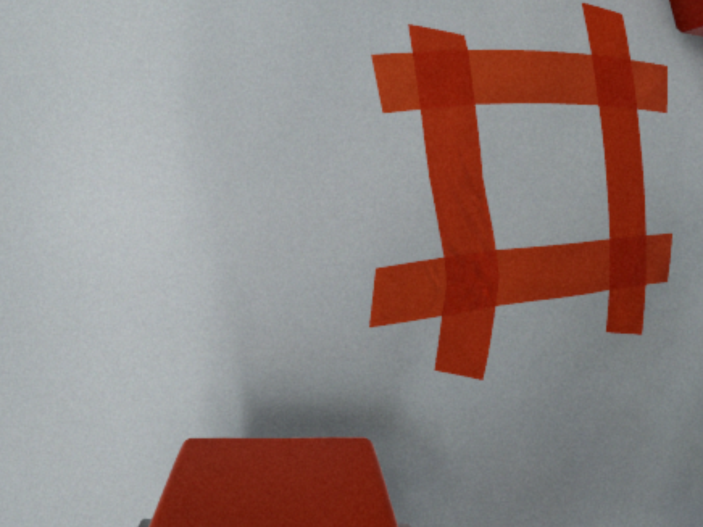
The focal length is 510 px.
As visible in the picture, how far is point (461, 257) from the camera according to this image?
0.159 metres

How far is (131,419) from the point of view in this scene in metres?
0.153

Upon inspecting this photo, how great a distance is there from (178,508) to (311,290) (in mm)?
80

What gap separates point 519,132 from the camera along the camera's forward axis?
15.6cm

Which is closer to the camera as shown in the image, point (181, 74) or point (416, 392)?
point (181, 74)

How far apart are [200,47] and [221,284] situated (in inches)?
2.88

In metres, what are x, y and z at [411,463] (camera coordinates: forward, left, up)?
(0.168, -0.022, -0.069)

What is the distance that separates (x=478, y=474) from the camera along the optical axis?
17.2 cm

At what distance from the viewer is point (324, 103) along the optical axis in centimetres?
14.7

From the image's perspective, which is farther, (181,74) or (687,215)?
(687,215)

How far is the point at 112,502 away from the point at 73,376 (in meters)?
0.051

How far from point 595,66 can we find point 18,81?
19.4cm

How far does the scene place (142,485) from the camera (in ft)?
0.515

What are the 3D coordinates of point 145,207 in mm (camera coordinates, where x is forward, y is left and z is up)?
(144, 62, 18)

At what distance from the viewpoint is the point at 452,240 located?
15.8 cm

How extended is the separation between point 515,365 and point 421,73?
0.101m

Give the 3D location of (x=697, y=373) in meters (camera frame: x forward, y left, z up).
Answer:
(0.181, -0.150, -0.044)

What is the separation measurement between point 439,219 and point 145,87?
9.9cm

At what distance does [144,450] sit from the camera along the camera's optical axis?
6.11 inches

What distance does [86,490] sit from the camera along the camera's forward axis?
0.155 meters
